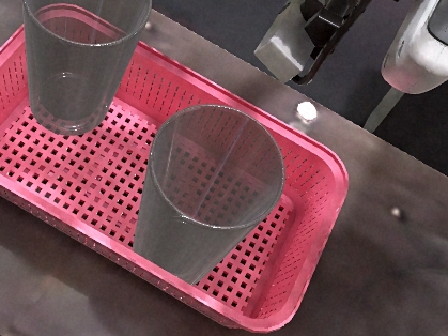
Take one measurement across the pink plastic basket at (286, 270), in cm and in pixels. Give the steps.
Real size ≈ 13.4 cm
Opposite edges: (96, 251), (197, 73)
Size in the image = √((197 - 96)² + (251 - 73)²) = 205 px
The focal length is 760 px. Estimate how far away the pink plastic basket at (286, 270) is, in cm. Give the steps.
Distance = focal length · real size / size in the image = 760 · 13.4 / 205 = 49.7 cm
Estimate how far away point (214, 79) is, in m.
0.585
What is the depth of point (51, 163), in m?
0.503
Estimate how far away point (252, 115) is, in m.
0.516
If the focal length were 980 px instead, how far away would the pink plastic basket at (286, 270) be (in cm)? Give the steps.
Distance = focal length · real size / size in the image = 980 · 13.4 / 205 = 64.1 cm
